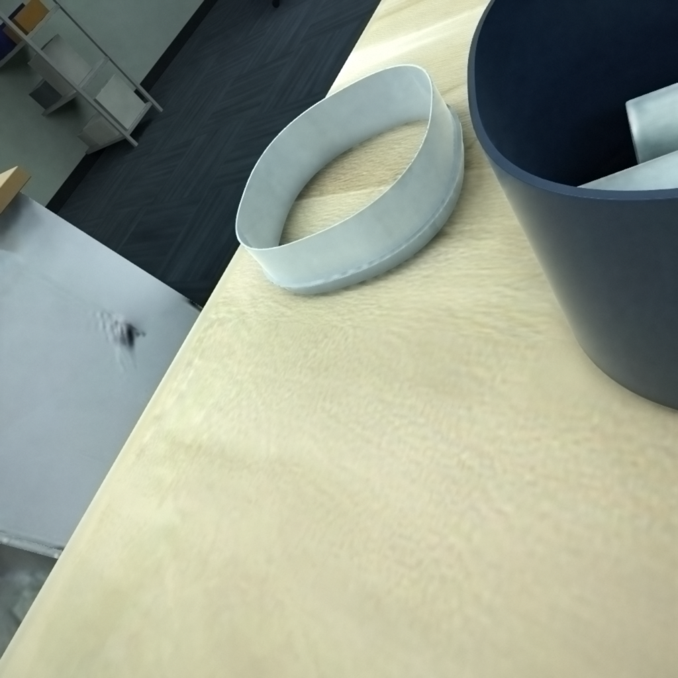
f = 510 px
Prompt: Give me the depth of the light grey ring seen at 279,175. (Unit: cm)
Response: 34.3

Prompt: I'd like the distance from the camera to point 472,152. (Unit: cm)
Response: 27.6

Prompt: Check: point 359,463 nearer than 30 cm to camera?
Response: yes

Prompt: Work out how far point 512,253 is from the camera's viewpoint. (Unit: cm)
Response: 22.3

Prompt: 34 cm — is point 394,285 closer than that to the camera?
Response: yes

Prompt: Estimate the real-world distance between point 359,463 and the light grey ring seen at 279,175. (Unit: cm)
Response: 21.5

Prompt: Distance from camera: which is greater, point 624,655 or point 158,549?
Response: point 158,549

